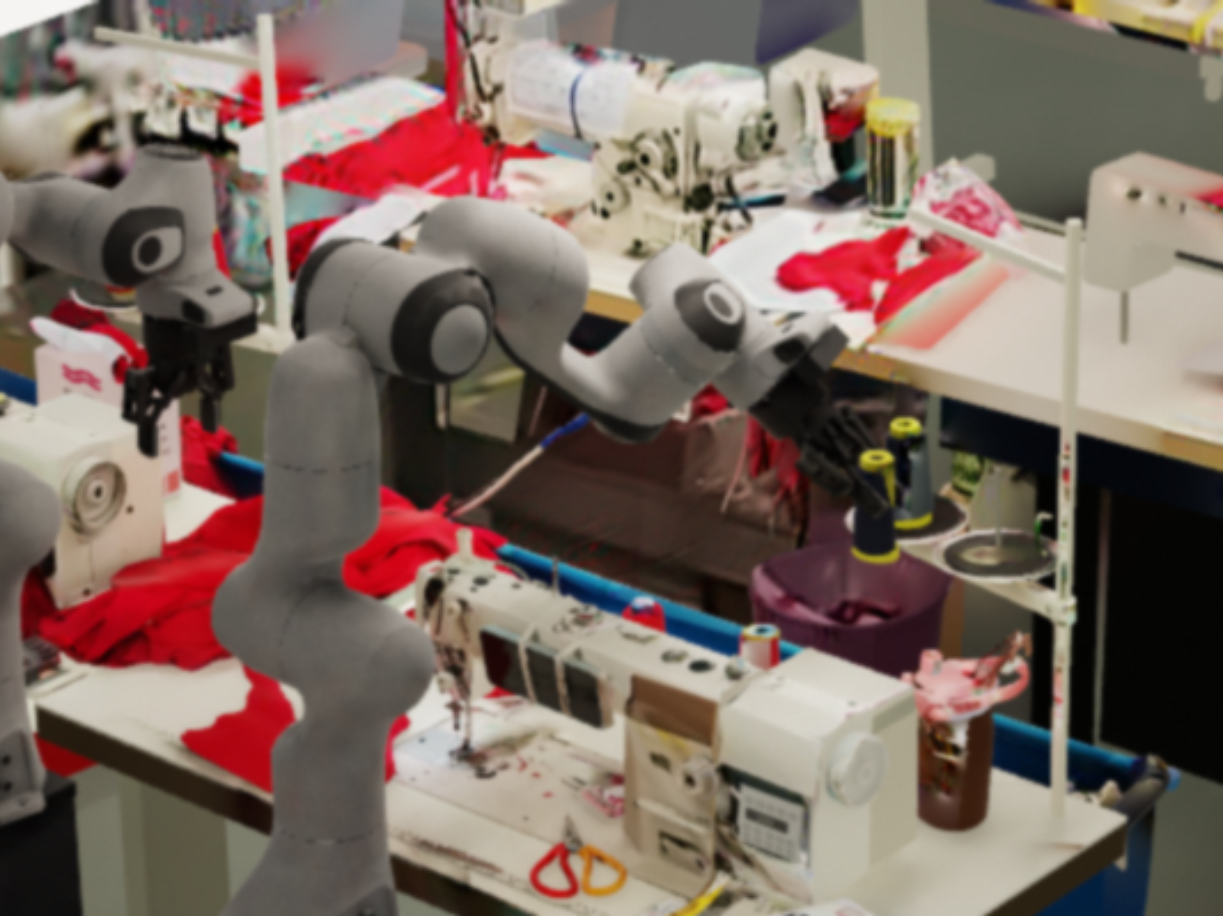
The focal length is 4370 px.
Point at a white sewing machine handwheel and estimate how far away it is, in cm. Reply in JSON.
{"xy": [866, 763], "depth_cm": 430.0}
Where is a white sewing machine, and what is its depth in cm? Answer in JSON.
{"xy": [785, 772], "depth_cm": 431.7}
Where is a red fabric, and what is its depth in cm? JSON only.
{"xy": [152, 586], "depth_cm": 492.7}
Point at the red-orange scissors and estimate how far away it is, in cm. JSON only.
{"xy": [565, 850], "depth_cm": 448.2}
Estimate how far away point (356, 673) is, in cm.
409.4
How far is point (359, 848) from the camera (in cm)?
423.2
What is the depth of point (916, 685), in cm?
448.6
